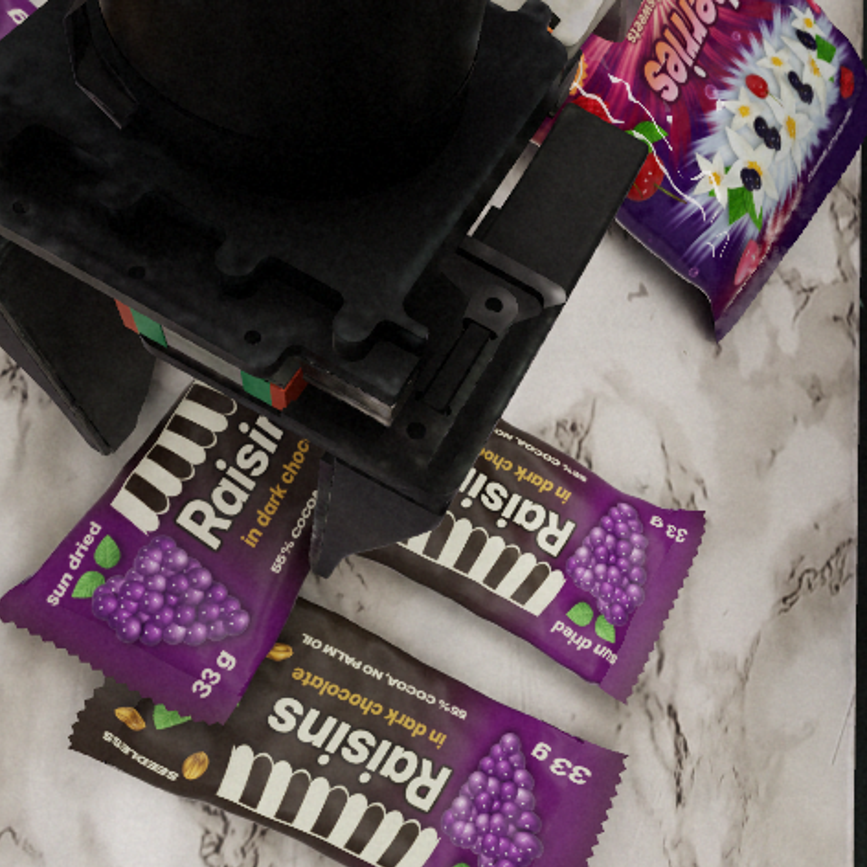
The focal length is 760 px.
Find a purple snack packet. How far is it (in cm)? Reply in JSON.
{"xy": [335, 717], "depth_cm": 19.9}
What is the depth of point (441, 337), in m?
0.14
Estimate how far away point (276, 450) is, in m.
0.20
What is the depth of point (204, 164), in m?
0.11
